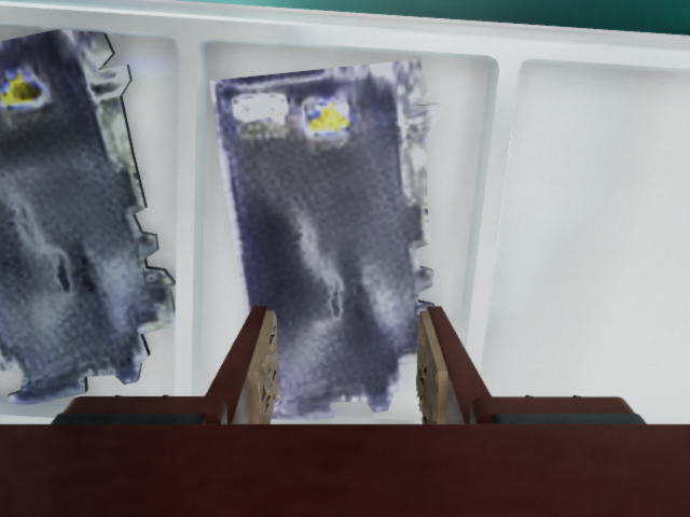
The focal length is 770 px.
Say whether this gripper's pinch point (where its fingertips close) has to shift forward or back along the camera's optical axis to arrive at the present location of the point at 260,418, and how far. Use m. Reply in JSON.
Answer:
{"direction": "back", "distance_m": 0.037}

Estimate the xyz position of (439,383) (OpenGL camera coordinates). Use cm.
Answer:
(1.9, -2.5, -15.4)

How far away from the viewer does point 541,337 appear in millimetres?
213

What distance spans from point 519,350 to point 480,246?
0.119 feet

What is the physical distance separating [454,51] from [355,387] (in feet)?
0.31

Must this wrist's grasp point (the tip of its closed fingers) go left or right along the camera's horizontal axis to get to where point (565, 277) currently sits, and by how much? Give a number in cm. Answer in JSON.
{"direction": "right", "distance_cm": 5.9}

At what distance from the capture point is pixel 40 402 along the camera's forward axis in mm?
214

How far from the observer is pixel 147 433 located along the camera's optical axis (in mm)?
108

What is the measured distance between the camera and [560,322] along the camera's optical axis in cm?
21.2

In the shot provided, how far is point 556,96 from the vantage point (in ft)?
0.64

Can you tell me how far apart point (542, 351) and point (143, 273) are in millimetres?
112

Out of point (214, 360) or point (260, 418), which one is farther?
point (214, 360)

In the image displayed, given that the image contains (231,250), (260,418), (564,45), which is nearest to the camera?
(260,418)

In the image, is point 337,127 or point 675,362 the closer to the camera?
point 337,127

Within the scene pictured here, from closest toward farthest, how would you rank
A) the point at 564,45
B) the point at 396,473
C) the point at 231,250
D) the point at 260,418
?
the point at 396,473 < the point at 260,418 < the point at 564,45 < the point at 231,250

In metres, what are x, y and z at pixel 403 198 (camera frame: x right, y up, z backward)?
(0.015, 0.016, -0.199)

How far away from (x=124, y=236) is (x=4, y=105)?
44 millimetres

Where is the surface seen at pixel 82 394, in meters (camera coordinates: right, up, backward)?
(-0.075, -0.039, -0.217)

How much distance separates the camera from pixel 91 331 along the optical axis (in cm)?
20.9

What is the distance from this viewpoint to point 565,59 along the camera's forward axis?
0.606 ft

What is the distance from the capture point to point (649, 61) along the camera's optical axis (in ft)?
0.61

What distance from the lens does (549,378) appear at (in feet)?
0.71

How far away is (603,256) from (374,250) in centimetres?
6.2

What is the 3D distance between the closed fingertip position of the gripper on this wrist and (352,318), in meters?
0.02

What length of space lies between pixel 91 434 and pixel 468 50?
0.12 metres

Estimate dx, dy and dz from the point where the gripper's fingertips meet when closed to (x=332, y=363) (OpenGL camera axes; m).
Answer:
(-0.004, -0.006, -0.017)

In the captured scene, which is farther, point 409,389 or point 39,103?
point 409,389
